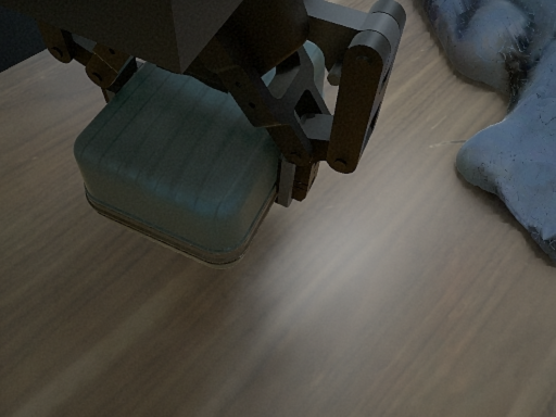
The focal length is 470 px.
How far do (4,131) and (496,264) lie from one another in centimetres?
32.7

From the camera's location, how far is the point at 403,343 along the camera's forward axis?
9.96 inches

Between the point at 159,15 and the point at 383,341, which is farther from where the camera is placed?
the point at 383,341

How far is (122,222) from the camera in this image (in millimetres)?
204

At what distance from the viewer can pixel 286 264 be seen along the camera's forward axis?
0.900ft

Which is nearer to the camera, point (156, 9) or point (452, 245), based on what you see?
point (156, 9)

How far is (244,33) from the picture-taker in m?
0.150

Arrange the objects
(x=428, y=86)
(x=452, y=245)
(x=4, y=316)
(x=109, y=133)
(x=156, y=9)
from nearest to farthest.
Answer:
(x=156, y=9) < (x=109, y=133) < (x=4, y=316) < (x=452, y=245) < (x=428, y=86)

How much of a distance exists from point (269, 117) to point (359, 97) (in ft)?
0.113

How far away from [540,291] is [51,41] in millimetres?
284

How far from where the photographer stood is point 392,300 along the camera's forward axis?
26.6cm

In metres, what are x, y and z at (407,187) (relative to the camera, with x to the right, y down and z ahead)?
(0.085, -0.014, 0.308)

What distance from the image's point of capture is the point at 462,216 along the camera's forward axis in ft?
0.978

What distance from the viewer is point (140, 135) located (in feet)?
0.609

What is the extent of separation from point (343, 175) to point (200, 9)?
246mm

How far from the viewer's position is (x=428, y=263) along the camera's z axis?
27.9 centimetres

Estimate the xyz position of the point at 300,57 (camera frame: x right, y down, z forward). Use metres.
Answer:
(0.008, -0.057, 0.178)
